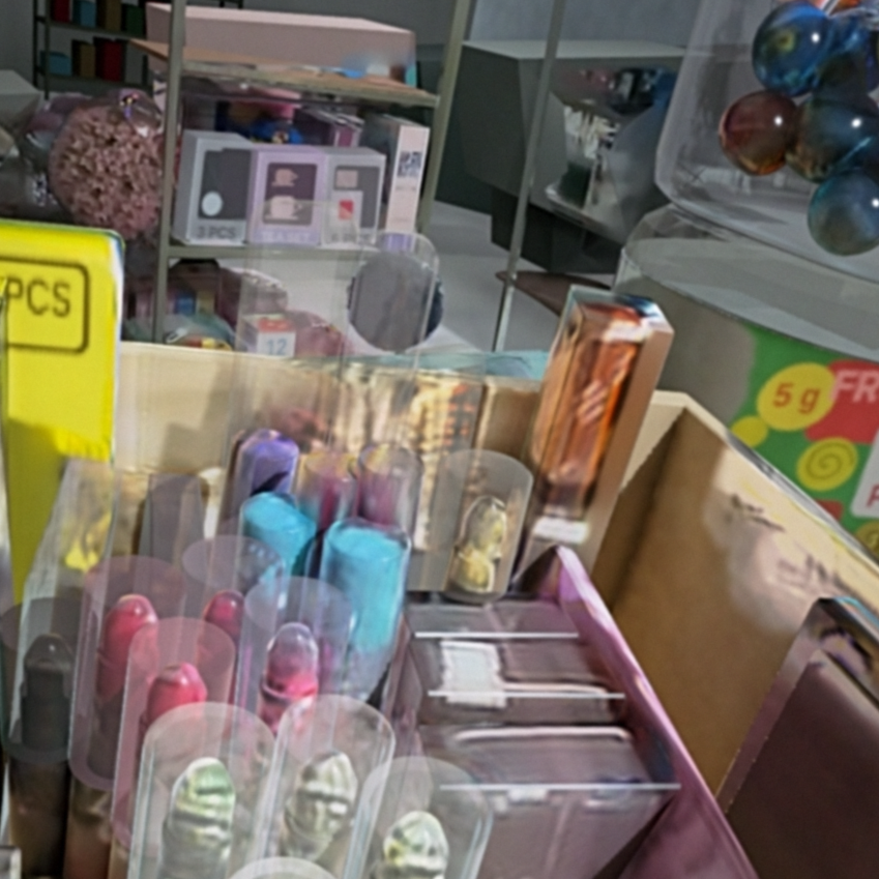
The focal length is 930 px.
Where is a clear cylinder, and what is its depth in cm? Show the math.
Position in the image: (291, 257)
Endpoints: (233, 364), (336, 375)
Size in the image = sqrt((336 - 233)^2 + (375 - 364)^2) = 104 px
Real size ≈ 2.3 cm
Depth = focal length * real size / size in the image = 930 * 2.3 / 104 = 20.6 cm
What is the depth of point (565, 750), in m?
0.18
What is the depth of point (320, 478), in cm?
19.5
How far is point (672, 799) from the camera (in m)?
0.18
